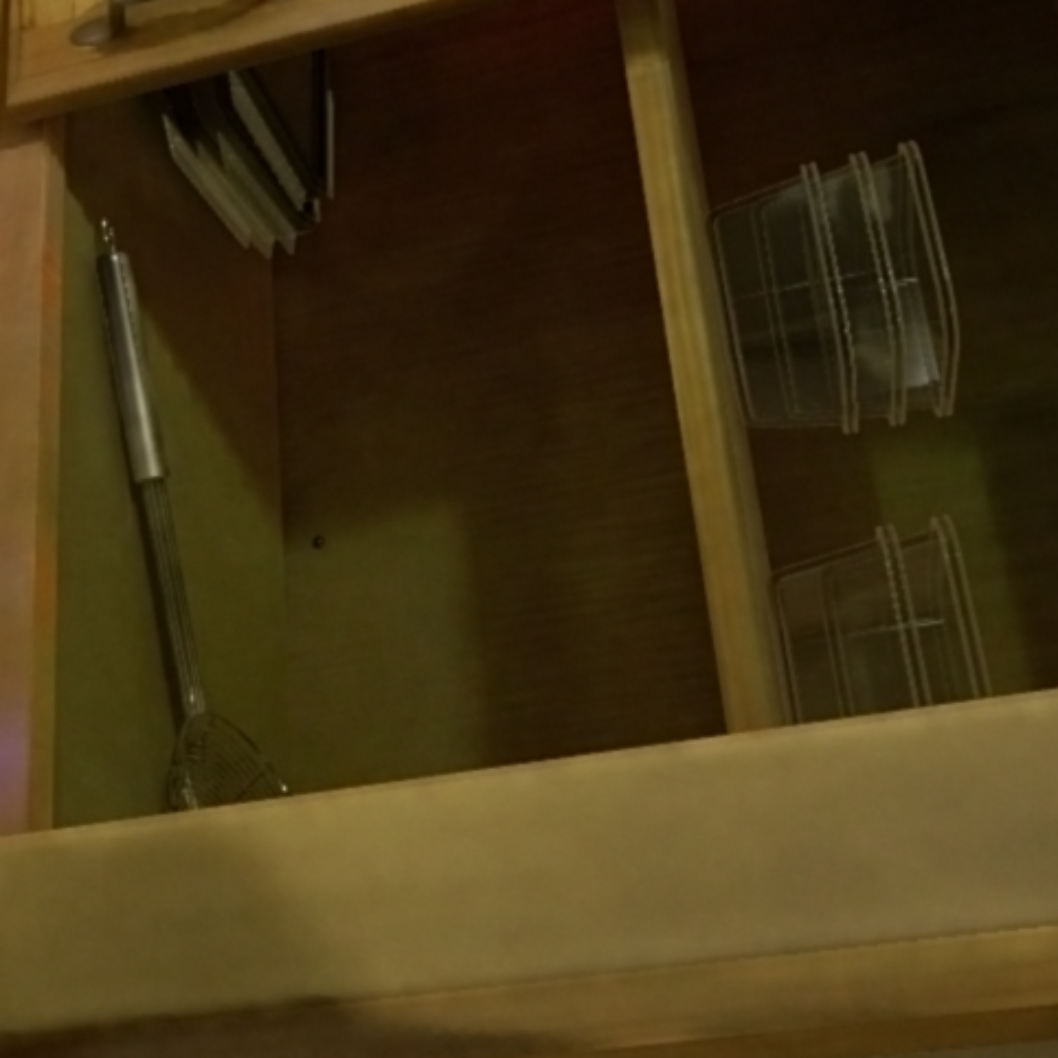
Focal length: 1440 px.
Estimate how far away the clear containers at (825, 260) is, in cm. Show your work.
True size ≈ 12.8 cm
Endpoints: (807, 167), (858, 418)
Size in pixels = √((858 - 807)² + (418 - 167)²) = 256 px
Depth = focal length · true size / size in pixels = 1440 · 12.8 / 256 = 72.0 cm
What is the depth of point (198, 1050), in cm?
10.3
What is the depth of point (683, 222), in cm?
64.0
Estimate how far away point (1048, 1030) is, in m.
0.473
